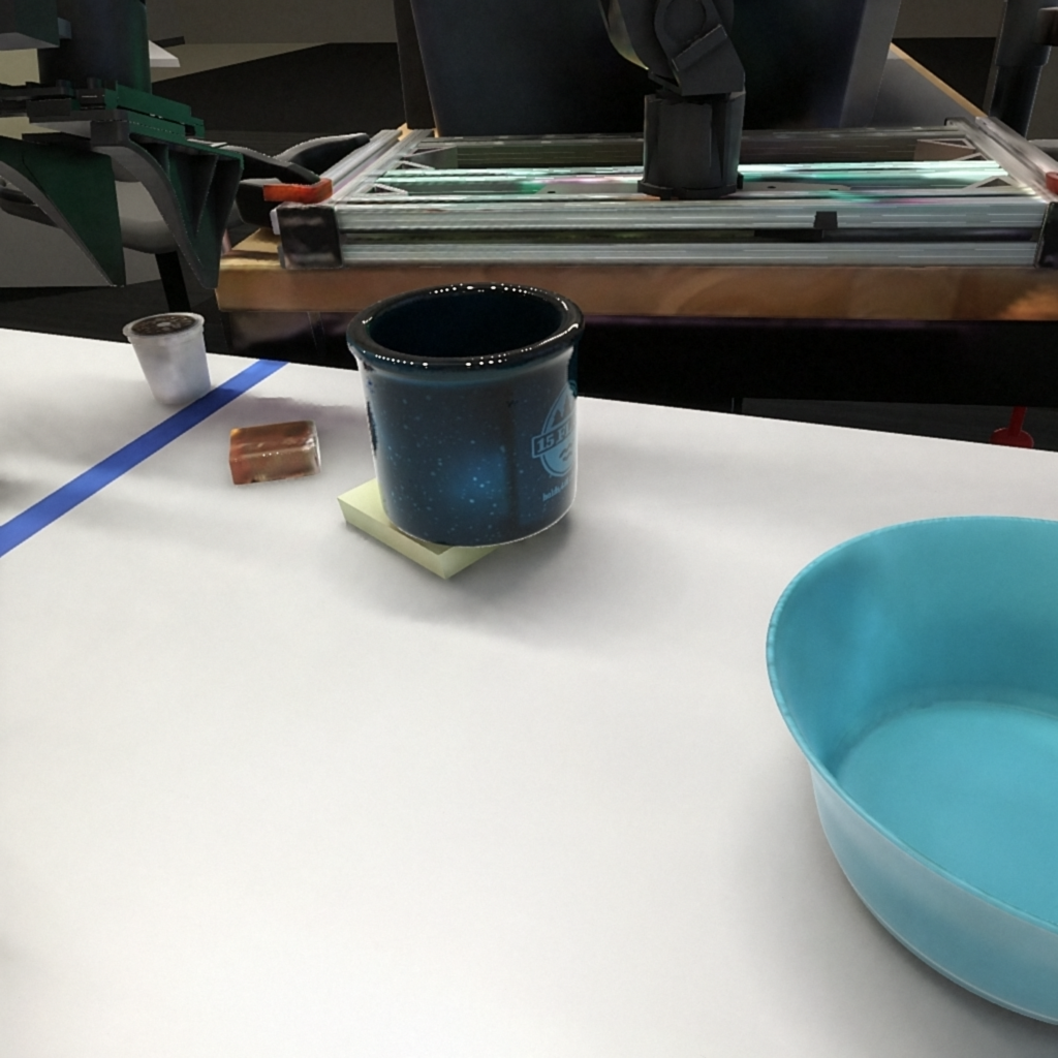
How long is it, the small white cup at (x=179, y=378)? 60mm
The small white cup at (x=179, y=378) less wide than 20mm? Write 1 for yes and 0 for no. 0
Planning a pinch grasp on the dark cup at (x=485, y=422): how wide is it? 93mm
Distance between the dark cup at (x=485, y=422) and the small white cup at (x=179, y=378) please 299mm
